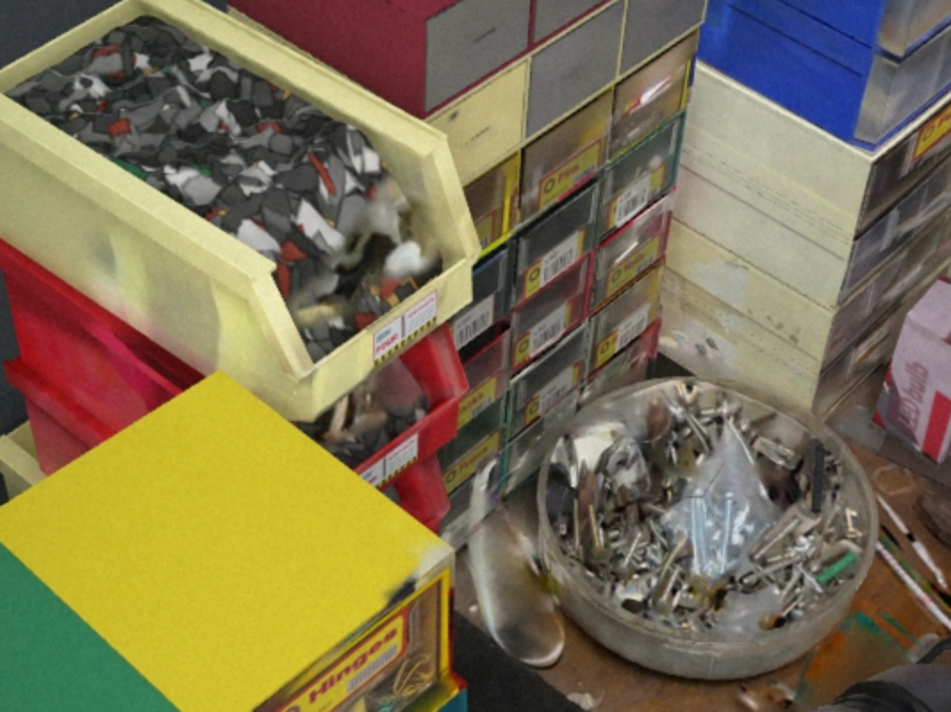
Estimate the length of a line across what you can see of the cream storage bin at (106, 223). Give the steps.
Actual size ~ 15.5 cm
Edge pixels: (138, 330), (291, 50)
Size in pixels = sqrt((291 - 138)**2 + (330 - 50)**2) = 319 px
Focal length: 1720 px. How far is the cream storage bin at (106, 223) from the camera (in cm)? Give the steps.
Distance = focal length * actual size / size in pixels = 1720 * 15.5 / 319 = 83.6 cm
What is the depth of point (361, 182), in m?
0.811
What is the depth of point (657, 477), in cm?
109.2
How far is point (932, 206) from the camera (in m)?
1.144
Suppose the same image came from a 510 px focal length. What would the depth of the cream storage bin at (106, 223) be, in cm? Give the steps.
Distance = focal length * actual size / size in pixels = 510 * 15.5 / 319 = 24.8 cm
